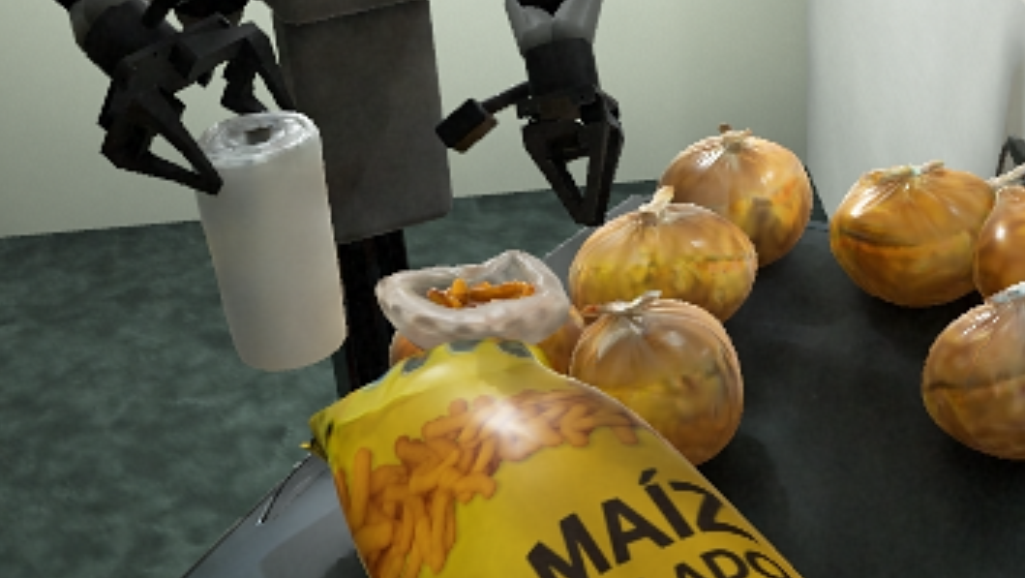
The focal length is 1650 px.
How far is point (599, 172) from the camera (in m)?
1.30
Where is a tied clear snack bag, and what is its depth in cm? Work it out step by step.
Pixel: (930, 257)
Endpoints: (836, 212), (975, 246)
Size in pixels = √((975 − 836)² + (246 − 212)²) = 143 px
Actual size ≈ 12.6 cm
Distance = focal length × actual size ÷ size in pixels = 1650 × 12.6 ÷ 143 = 145.4 cm
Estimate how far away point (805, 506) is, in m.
1.26
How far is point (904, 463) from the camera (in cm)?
129.8
